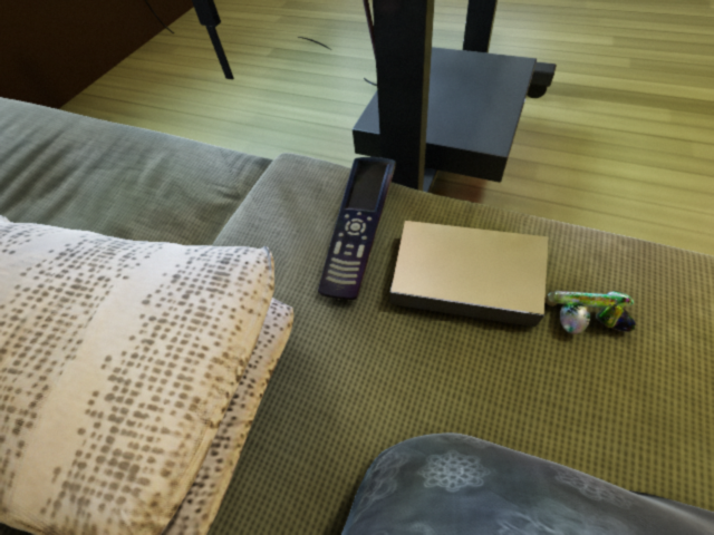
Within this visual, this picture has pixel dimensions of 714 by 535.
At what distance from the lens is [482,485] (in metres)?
0.291

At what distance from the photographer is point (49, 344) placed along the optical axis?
31.6 centimetres

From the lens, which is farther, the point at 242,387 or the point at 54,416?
the point at 242,387

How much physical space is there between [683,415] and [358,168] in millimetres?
471

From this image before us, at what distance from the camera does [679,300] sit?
1.469 feet

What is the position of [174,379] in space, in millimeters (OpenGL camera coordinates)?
(-144, -88, -304)

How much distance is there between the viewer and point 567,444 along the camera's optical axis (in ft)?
1.275

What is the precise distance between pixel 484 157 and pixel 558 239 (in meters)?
0.584

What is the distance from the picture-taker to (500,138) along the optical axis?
1038 millimetres

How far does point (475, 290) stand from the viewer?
440 mm

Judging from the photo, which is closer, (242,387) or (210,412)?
(210,412)

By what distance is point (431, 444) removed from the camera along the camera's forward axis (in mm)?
355

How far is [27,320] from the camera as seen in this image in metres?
0.325

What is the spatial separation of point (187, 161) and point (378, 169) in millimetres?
357

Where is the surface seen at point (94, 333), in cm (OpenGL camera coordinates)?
(-21.5, -5.4, -31.6)

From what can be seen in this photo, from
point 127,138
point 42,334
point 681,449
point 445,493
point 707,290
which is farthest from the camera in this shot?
point 127,138

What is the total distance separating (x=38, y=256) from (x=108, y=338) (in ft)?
0.425
